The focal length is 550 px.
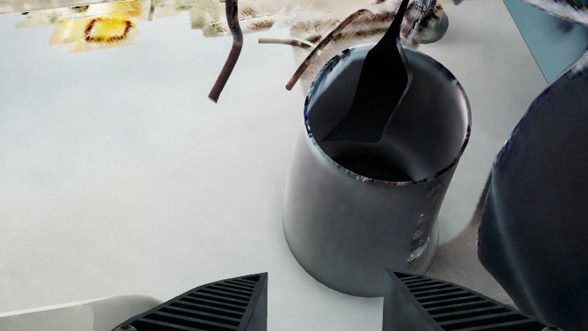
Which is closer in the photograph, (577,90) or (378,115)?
(577,90)

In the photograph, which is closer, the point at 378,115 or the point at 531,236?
the point at 531,236

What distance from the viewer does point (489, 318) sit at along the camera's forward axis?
0.334ft

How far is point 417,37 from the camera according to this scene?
1.213 feet

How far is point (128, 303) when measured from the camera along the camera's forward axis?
6.88 inches

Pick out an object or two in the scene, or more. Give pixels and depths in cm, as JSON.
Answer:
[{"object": "dark container", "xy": [368, 174], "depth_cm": 31.7}]

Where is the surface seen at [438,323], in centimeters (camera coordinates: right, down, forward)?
(2.6, 2.8, 9.8)

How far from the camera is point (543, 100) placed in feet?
0.540

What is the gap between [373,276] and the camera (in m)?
0.259

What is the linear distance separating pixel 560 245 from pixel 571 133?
0.032 meters

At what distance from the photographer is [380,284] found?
0.267m

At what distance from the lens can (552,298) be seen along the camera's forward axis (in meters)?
0.149

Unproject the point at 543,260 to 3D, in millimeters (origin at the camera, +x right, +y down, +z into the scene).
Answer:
(69, 26, 151)

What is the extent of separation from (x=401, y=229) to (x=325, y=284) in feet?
0.230

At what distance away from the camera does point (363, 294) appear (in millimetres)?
276

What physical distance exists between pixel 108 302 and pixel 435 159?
0.152 meters

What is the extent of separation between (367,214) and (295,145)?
0.159ft

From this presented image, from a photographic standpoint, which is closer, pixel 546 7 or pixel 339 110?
pixel 546 7
